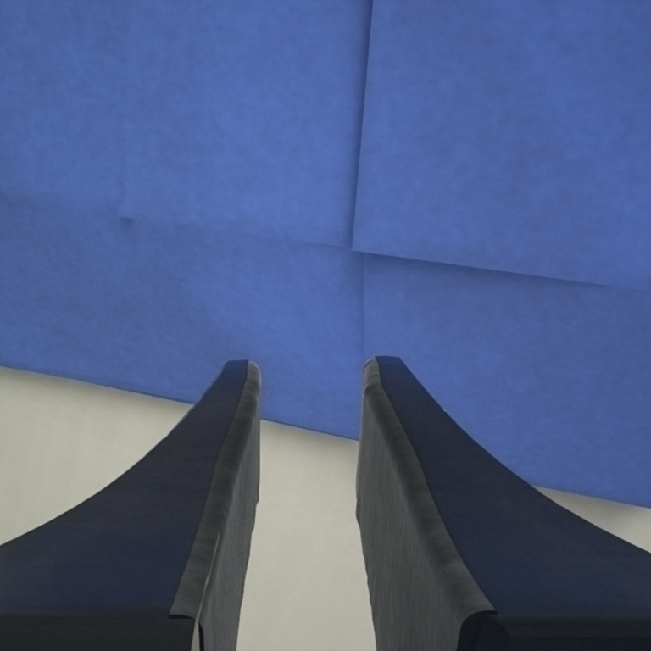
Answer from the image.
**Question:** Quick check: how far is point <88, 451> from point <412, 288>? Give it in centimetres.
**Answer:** 15.2 centimetres

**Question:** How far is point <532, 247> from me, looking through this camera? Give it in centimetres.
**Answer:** 17.4 centimetres

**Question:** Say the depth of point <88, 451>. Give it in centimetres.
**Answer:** 27.7 centimetres

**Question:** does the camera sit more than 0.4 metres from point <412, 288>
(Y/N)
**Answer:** N

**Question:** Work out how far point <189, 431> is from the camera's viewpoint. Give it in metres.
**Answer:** 0.093 metres

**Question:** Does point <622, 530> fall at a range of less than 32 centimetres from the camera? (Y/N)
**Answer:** Y

